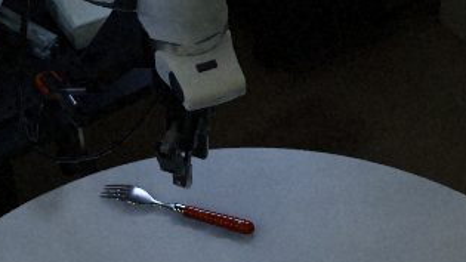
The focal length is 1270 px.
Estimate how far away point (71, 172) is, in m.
1.68
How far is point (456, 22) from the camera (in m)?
2.80
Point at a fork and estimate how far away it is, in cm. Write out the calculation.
Location: (130, 196)
Endpoints: (103, 188), (254, 227)
Size in the image = sqrt((254 - 103)^2 + (227 - 188)^2) = 156 px
Real size ≈ 19.3 cm
Distance = focal length * real size / size in the image = 1270 * 19.3 / 156 = 157.1 cm
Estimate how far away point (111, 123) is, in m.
2.64
